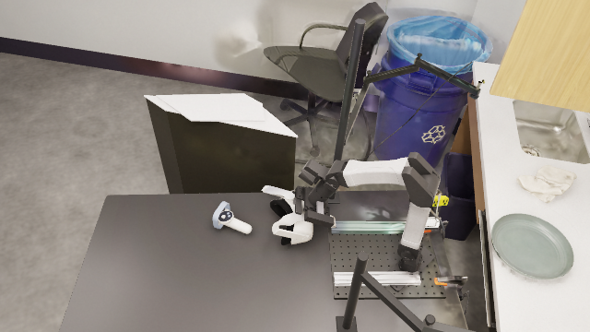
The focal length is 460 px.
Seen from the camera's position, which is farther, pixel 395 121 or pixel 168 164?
pixel 395 121

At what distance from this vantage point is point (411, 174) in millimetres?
1185

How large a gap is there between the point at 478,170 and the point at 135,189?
1914 millimetres

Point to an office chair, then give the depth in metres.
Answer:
(331, 77), 2.788 metres

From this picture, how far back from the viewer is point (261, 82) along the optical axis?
132.63 inches

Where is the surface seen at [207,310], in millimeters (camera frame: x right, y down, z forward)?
(-264, 437, 1400)

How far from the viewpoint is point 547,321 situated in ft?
4.327

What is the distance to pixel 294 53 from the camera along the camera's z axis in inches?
116.73

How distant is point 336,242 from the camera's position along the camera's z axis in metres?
1.572

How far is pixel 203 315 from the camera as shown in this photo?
1.387 metres

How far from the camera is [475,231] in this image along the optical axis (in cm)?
261.0

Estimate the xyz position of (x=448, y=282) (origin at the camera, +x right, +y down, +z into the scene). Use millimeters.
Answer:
(487, 370, 1464)

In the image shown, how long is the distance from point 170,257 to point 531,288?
1136mm

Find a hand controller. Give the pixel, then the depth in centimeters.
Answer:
[242, 227], 158.1 centimeters

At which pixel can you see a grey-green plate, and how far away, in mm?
(534, 248), 1485 mm

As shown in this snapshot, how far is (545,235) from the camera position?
1.523 metres

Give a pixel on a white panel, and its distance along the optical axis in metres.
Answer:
[210,105], 2.140 metres

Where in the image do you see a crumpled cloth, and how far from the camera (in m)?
(561, 180), 1.663 m

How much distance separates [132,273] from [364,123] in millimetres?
2134

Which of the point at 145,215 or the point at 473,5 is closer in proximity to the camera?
the point at 145,215

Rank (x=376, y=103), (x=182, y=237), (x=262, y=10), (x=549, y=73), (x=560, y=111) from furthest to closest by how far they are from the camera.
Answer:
(x=376, y=103)
(x=262, y=10)
(x=560, y=111)
(x=182, y=237)
(x=549, y=73)

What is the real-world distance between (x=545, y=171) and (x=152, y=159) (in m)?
2.205
